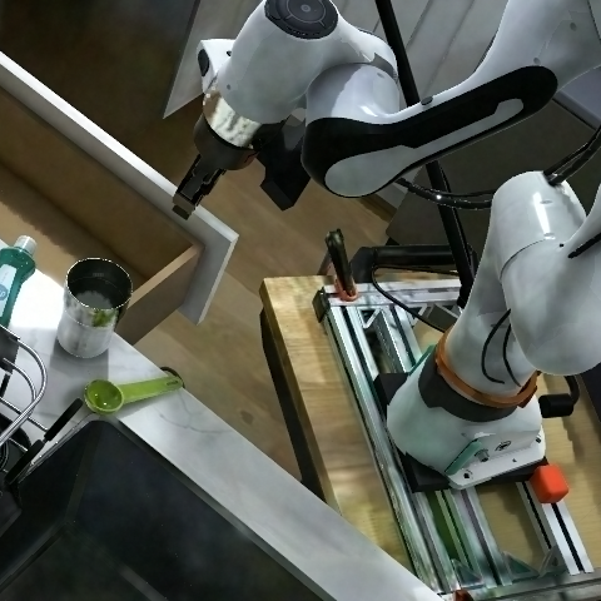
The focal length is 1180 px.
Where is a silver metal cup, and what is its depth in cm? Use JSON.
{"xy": [83, 306], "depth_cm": 119.0}
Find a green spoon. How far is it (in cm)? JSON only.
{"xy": [95, 396], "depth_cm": 123.8}
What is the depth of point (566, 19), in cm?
108.9
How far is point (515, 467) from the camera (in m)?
1.548
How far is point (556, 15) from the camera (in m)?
1.091
